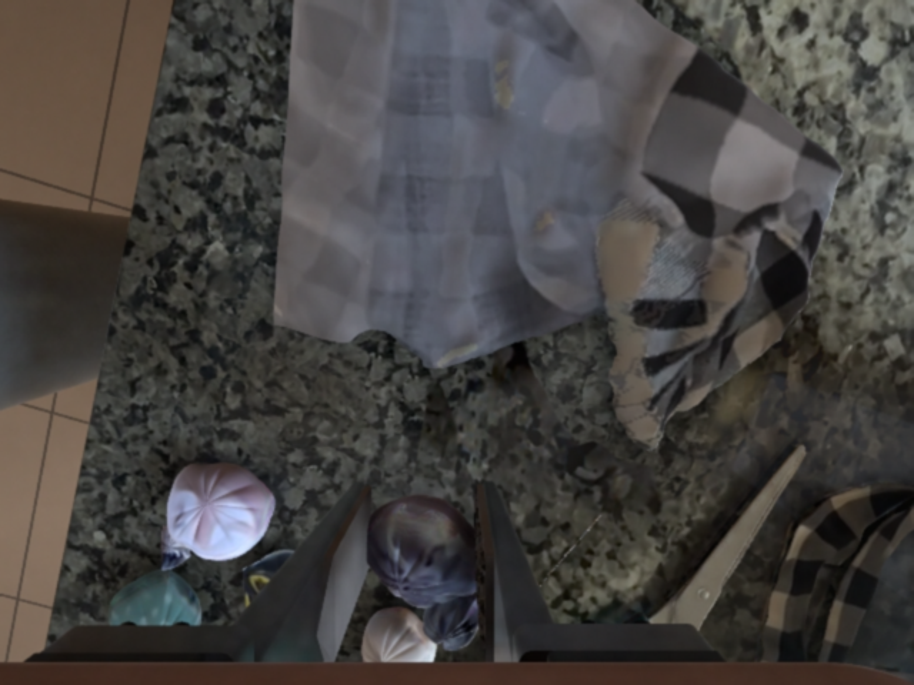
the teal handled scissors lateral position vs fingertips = 11.9cm to the right
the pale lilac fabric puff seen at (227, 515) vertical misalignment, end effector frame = 1.1cm down
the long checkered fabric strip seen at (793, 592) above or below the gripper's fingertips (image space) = Below
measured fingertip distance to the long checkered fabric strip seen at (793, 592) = 18.5cm
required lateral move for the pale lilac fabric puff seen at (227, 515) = Left
